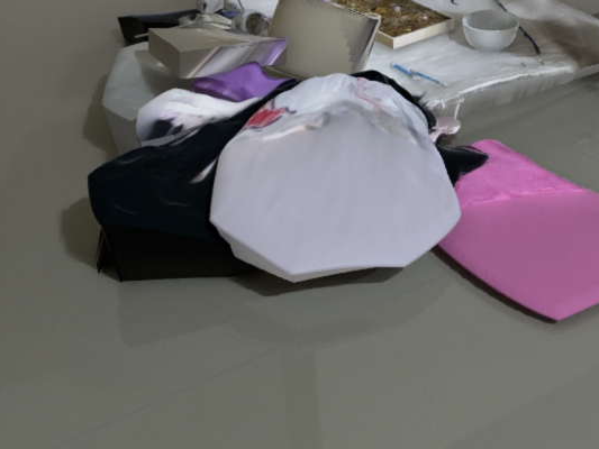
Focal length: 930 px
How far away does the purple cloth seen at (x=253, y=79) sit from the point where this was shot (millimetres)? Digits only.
1188
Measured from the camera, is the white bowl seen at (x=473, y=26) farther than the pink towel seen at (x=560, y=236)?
yep
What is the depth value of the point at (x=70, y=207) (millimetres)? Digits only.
1178
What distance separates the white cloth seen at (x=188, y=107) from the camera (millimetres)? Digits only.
1133
